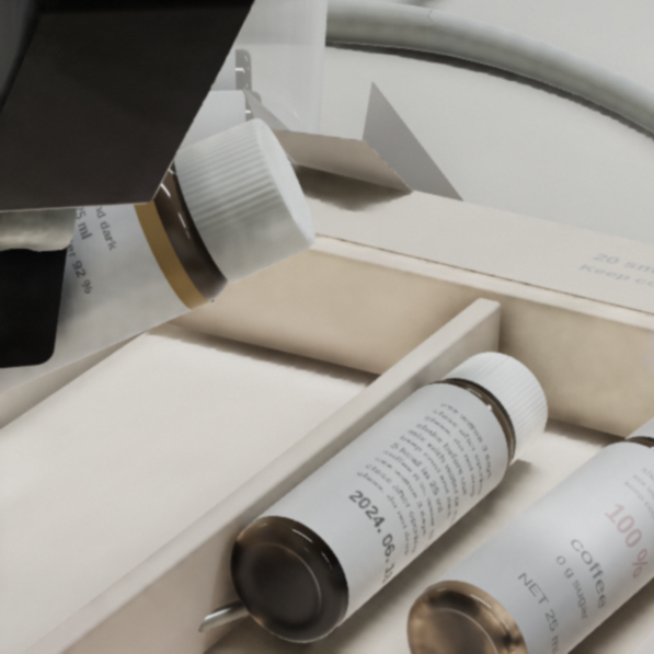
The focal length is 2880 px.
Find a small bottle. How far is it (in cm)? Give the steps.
Pixel: (416, 442)
Endpoints: (328, 460), (415, 557)
Size in pixels = sqrt((415 - 328)^2 + (557 - 460)^2) = 130 px
Real size: about 2.4 cm
Distance from the camera = focal length * real size / size in pixels = 2880 * 2.4 / 130 = 53.2 cm
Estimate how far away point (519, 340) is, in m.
0.583
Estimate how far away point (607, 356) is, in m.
0.573
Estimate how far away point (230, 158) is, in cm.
42.1
